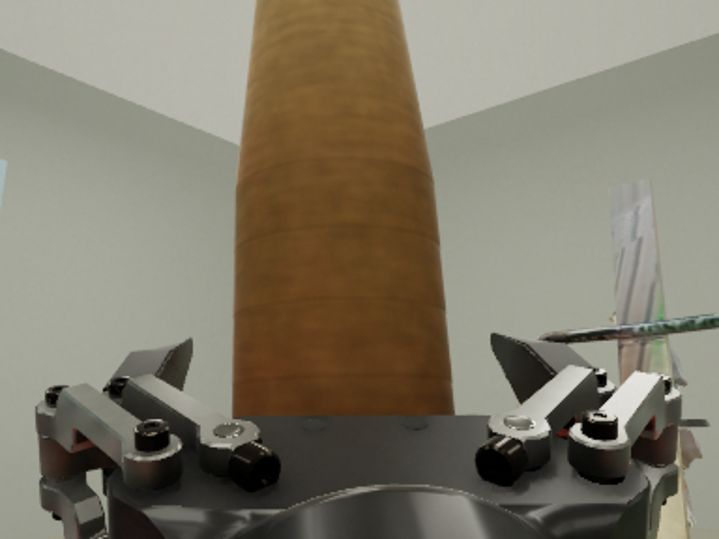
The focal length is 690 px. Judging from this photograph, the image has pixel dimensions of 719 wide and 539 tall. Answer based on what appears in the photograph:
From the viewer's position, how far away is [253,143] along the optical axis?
21.8cm

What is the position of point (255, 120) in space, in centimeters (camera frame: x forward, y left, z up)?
(22.1, 3.4, 4.9)

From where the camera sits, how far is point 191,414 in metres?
0.132

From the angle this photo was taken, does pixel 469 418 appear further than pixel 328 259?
No

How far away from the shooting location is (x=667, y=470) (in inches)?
6.48

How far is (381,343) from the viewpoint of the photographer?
194 millimetres

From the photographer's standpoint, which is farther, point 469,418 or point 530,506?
point 469,418

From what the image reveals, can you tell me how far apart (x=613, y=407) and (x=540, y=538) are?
0.138 feet

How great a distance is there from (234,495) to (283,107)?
0.131 m

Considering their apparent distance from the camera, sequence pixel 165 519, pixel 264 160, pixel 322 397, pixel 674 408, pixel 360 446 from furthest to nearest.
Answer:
pixel 264 160 → pixel 322 397 → pixel 674 408 → pixel 360 446 → pixel 165 519

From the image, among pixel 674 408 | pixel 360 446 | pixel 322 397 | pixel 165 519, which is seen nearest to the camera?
pixel 165 519

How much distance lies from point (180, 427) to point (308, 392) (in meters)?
0.061

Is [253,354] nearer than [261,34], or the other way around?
[253,354]

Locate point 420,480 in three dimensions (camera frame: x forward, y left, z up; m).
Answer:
(0.123, -0.010, -0.035)

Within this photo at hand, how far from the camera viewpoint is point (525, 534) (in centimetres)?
9.8

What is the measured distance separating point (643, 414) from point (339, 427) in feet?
0.191

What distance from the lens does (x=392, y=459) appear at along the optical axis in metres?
0.130

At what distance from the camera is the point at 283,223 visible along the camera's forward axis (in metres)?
0.203

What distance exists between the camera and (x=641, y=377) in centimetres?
15.3

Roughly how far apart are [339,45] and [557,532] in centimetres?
15.7

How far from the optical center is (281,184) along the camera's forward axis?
8.11 inches

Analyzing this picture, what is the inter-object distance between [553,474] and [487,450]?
1.4 centimetres

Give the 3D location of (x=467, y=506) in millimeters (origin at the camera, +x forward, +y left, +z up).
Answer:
(95, -14, -30)
